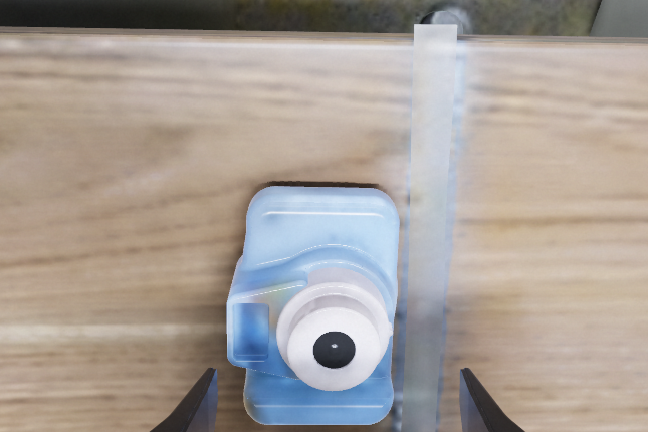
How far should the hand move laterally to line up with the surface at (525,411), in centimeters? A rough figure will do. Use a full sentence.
Measured left/right from the fingertips, the surface at (525,411) sits 7 centimeters to the right.
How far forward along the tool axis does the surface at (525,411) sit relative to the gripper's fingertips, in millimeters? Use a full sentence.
The along-axis distance from the fingertips to the surface at (525,411) works out to 61 millimeters.
